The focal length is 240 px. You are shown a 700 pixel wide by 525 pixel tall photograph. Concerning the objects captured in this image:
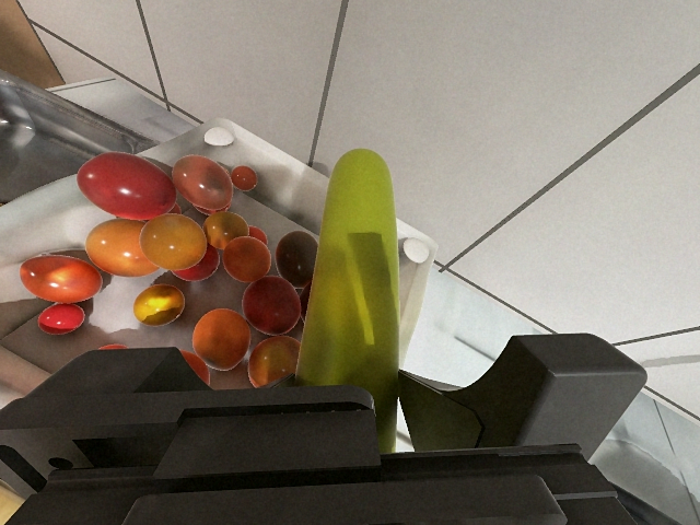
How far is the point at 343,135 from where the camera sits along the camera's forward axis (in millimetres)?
402

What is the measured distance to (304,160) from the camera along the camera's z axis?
471mm

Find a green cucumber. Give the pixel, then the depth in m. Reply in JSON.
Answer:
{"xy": [350, 352], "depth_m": 0.129}

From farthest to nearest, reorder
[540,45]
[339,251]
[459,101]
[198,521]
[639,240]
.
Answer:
[639,240] → [459,101] → [540,45] → [339,251] → [198,521]

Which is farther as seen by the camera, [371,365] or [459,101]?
[459,101]

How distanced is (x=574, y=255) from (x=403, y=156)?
315 mm

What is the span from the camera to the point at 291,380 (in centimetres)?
13.7

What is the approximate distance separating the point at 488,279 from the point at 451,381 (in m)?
0.22

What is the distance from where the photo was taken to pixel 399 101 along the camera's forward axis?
33.4 centimetres

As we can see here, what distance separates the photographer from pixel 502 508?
0.087 ft

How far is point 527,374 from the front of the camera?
0.05 metres

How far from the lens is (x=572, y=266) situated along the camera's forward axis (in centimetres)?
39.6

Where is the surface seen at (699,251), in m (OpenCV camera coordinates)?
(0.453, -0.015, 0.312)

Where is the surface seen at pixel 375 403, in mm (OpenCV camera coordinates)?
(13, 73, 125)

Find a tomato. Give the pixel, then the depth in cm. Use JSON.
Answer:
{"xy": [129, 197], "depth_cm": 25.1}

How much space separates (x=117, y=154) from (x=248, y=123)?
0.27 meters

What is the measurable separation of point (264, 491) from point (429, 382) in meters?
0.09

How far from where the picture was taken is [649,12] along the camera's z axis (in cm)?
21.0

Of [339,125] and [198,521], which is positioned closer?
[198,521]
